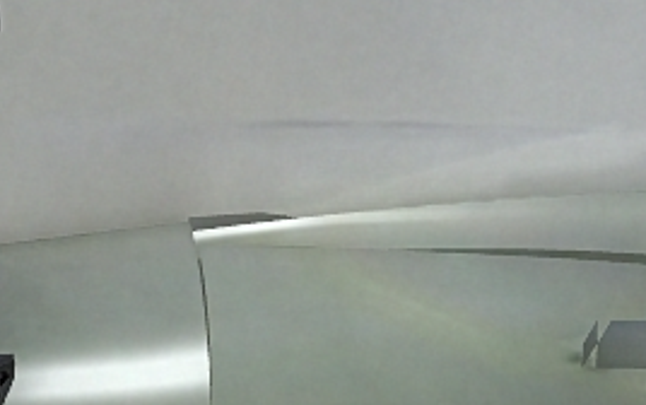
Find the depth of the spot at x=8, y=321.
around 9.8 in

Would you say the spot at x=222, y=300 sits under 7 in away from the camera?
no

Does the spot at x=169, y=112 or the spot at x=637, y=148 sit farther from the camera?
the spot at x=637, y=148

From where this photo was taken, how far away is the spot at x=30, y=179?
around 10.4 in

How far off is the spot at x=374, y=338 from whoever took this picture?
around 11.3 in

Camera-to-spot at x=78, y=271 range?
around 10.3 in

If you measured straight from the spot at x=78, y=271 to the spot at x=8, y=321 with a ruler, what would you get?
around 0.8 in

